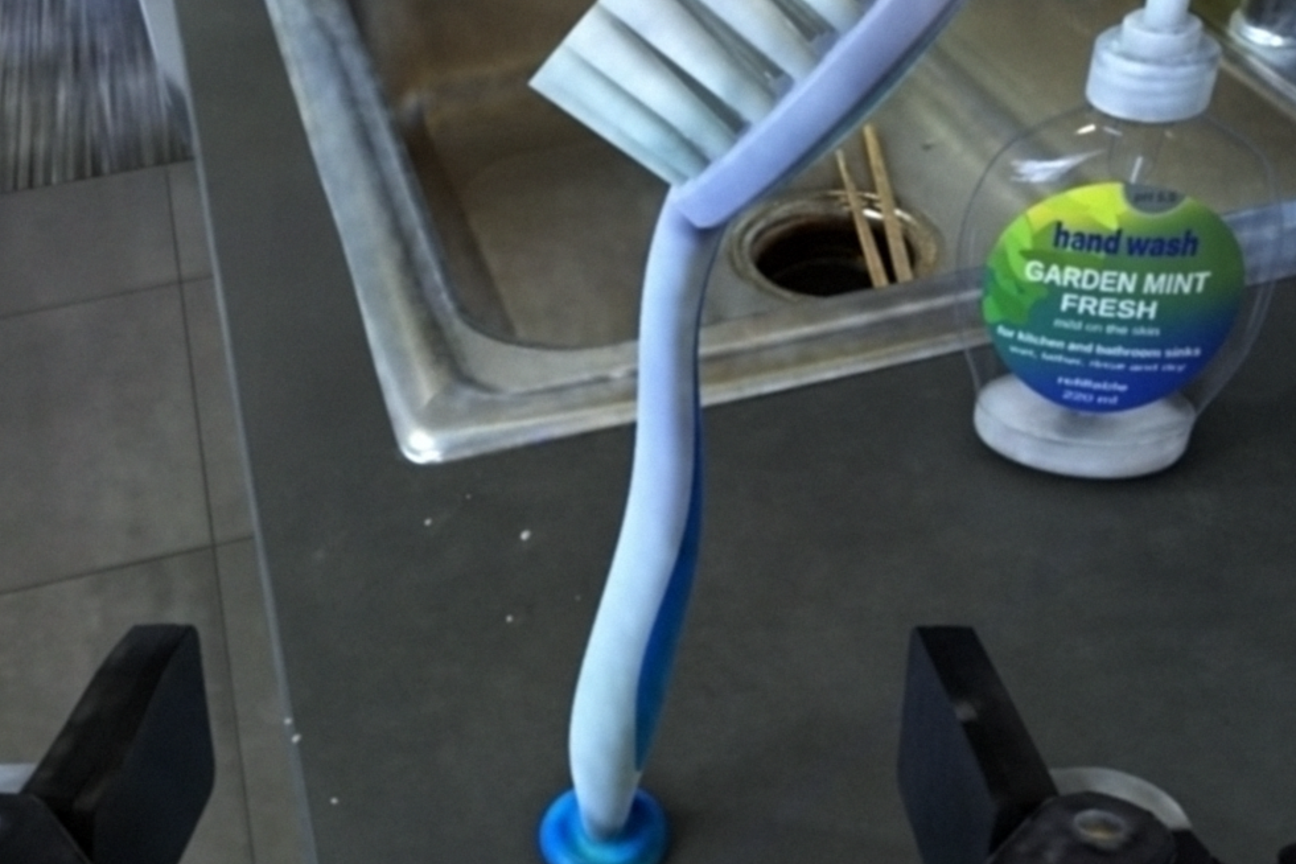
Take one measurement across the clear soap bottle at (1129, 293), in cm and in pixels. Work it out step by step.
Physical size ≈ 8.4 cm
Edge pixels: (955, 277), (1266, 306)
Size in pixels = sqrt((1266 - 955)^2 + (306 - 277)^2) = 312 px
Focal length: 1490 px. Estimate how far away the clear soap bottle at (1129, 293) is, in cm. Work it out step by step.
Distance = focal length * physical size / size in pixels = 1490 * 8.4 / 312 = 40.1 cm
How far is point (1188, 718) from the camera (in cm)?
38.2
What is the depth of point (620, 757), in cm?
32.5
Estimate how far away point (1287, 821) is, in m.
0.36
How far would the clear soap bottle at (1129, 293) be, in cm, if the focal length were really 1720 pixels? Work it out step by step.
Distance = focal length * physical size / size in pixels = 1720 * 8.4 / 312 = 46.3 cm
